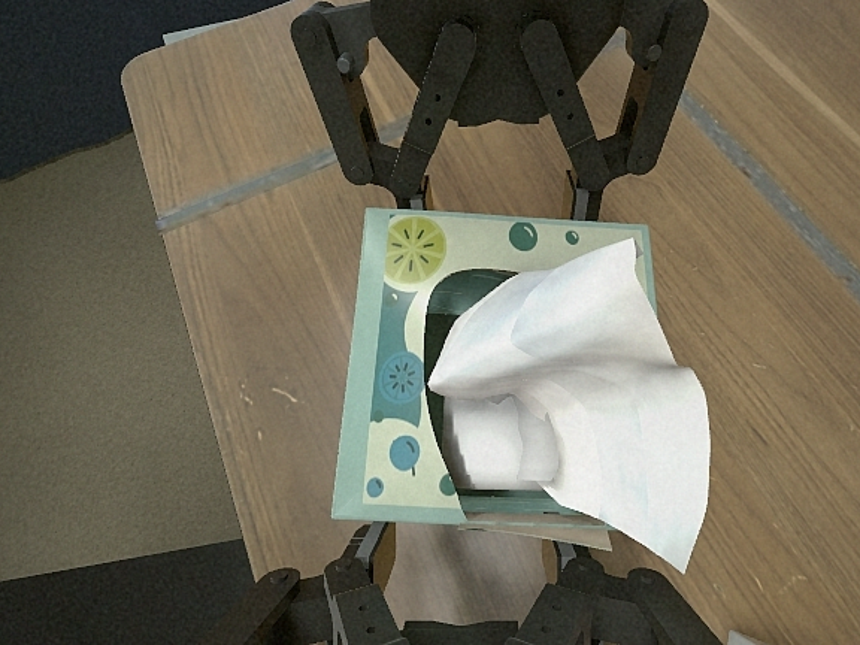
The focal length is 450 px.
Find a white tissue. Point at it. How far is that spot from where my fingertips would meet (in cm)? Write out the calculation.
Where the fingertips would meet: pixel (468, 535), depth ≈ 18.8 cm
White tissue: pixel (626, 414), depth ≈ 13.3 cm
Ahead = object depth - fingertip depth = 13.3 - 18.8 = -5.5 cm
Right of the fingertips ≈ 4.9 cm
Down from the fingertips ≈ -6.2 cm
Total distance = √(ahead² + right² + down²) = √((-5.5)² + 4.9² + (-6.2)²) = 9.6 cm
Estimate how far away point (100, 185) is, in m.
1.51
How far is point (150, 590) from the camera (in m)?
0.49
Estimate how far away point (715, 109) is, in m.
0.40
